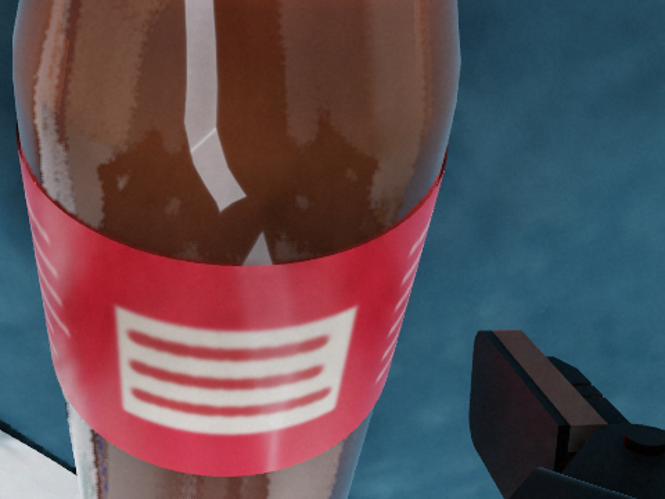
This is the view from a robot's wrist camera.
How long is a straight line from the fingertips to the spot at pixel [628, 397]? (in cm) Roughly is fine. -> I'd put it at 12 centimetres.
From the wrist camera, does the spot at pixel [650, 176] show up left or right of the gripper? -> I'd say right.
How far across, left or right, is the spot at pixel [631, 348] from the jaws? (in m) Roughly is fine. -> 0.10 metres to the right to line up with the spot at pixel [631, 348].
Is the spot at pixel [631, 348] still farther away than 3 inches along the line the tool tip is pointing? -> No
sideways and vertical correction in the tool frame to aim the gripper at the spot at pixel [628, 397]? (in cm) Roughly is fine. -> The in-plane displacement from the gripper axis to the spot at pixel [628, 397] amounts to 10 centimetres to the right and 3 centimetres down.
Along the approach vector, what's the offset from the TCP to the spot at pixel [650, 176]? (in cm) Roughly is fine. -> 2 centimetres from the fingertips.
